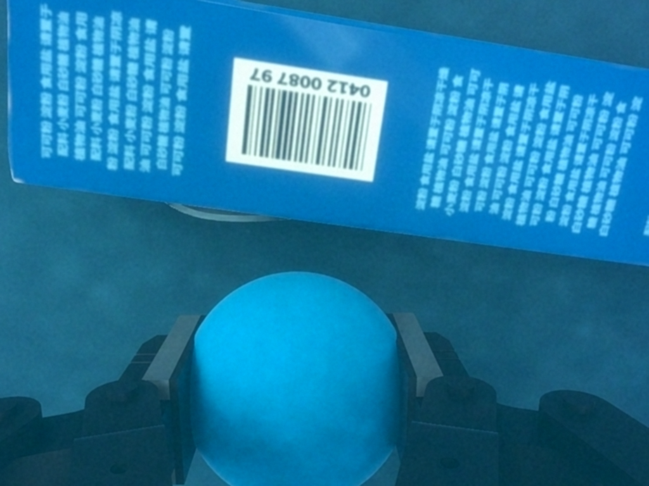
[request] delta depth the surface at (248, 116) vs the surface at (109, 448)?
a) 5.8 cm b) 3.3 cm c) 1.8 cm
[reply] a
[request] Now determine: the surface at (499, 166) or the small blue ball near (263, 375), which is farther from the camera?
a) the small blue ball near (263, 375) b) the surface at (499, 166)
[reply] b
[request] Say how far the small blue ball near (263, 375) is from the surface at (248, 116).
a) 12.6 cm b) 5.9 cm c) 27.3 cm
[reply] b
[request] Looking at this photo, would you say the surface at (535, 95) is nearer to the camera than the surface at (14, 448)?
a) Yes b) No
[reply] b
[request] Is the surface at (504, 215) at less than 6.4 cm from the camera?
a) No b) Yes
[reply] a
